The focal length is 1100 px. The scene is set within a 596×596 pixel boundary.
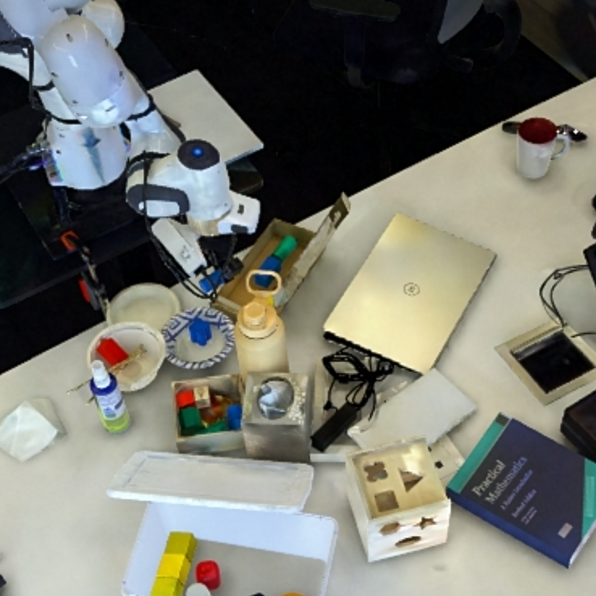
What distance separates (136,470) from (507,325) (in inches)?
30.66

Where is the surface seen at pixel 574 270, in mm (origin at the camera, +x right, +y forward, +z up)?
(555, 2230, 54)

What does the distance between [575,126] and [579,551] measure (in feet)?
3.473

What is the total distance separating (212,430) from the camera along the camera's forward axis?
6.583 ft

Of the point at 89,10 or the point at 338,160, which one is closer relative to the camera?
the point at 89,10

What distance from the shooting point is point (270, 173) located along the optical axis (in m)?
3.552

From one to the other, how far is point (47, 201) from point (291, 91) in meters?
1.713

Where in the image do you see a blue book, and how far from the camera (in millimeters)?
(514, 483), 1882 millimeters

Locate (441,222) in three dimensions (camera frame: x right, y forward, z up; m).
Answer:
(0.304, 2.346, 0.160)

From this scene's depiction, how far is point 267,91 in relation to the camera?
381.0 cm

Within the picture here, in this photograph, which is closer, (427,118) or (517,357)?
(517,357)

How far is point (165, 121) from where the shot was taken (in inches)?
75.96

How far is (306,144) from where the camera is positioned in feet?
11.901

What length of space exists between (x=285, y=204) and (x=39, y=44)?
185.3 cm

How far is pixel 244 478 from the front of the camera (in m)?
1.905

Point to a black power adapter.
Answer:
(328, 428)

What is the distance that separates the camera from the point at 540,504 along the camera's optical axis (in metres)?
1.855

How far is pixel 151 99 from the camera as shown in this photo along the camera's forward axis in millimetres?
1875

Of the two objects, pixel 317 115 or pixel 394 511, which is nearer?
pixel 394 511

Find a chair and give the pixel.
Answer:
(360, 18)
